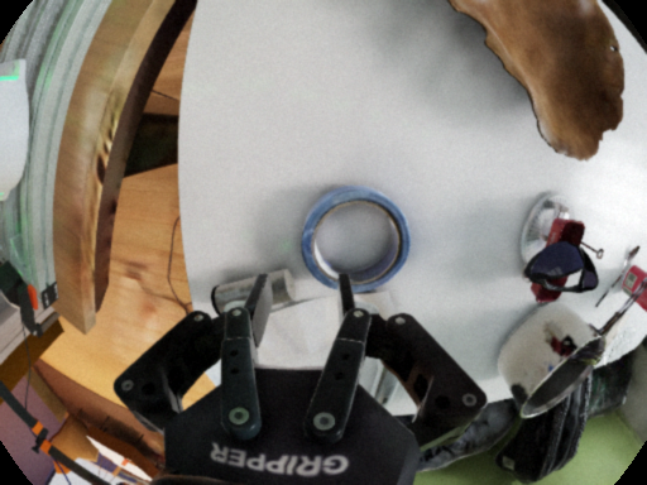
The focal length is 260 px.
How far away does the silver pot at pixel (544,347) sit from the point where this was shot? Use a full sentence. The depth of the silver pot at pixel (544,347) is 23.4 cm.
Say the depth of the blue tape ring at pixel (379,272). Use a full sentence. Seen from the camera, the blue tape ring at pixel (379,272) lies at a depth of 23.8 cm.
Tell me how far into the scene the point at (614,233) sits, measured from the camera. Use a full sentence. From the lens, the point at (614,233) is about 24.0 cm away.
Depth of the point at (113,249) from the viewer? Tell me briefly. The depth of the point at (113,249) is 102.4 cm.
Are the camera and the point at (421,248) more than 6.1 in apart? yes
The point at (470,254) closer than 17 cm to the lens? no
